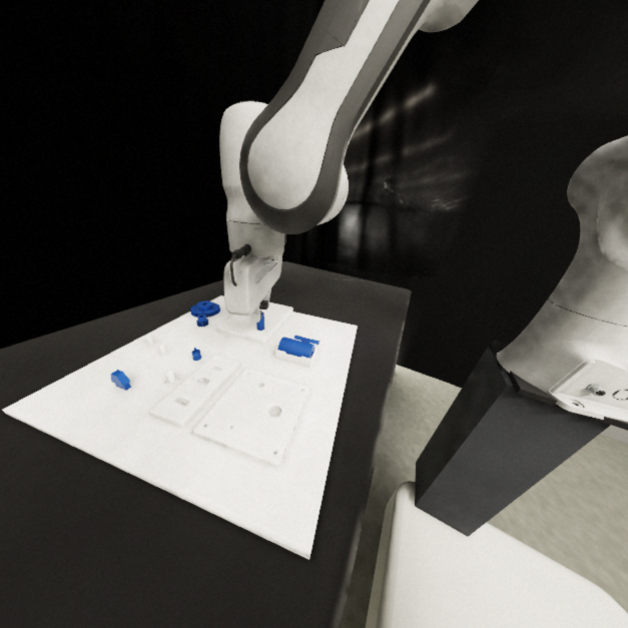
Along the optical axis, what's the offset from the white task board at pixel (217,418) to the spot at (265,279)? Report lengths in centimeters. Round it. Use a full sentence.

Depth-wise, the spot at (265,279) exceeds the white task board at pixel (217,418) by 10 centimeters.

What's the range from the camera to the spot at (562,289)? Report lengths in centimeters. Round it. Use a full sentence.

From the viewpoint of this photo, the spot at (562,289) is 33 centimeters away.

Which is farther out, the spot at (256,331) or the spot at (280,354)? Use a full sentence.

Of the spot at (256,331) and the spot at (280,354), the camera is farther from the spot at (256,331).

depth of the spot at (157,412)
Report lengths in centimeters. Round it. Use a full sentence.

Seen from the camera, the spot at (157,412) lies at a depth of 25 centimeters.

